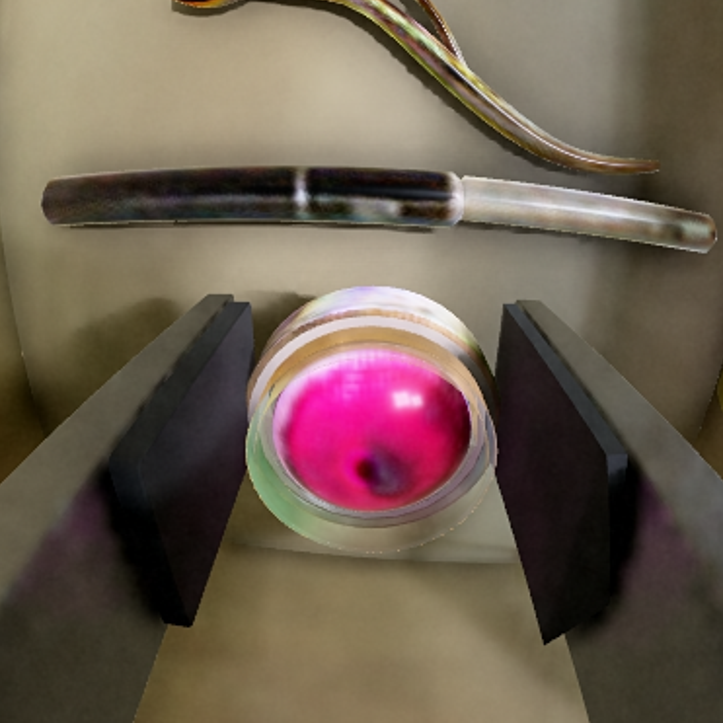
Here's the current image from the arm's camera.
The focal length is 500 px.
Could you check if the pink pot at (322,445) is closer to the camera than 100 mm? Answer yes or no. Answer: yes
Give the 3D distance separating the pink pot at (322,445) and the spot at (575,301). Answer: 69 mm
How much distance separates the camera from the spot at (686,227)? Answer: 87 mm
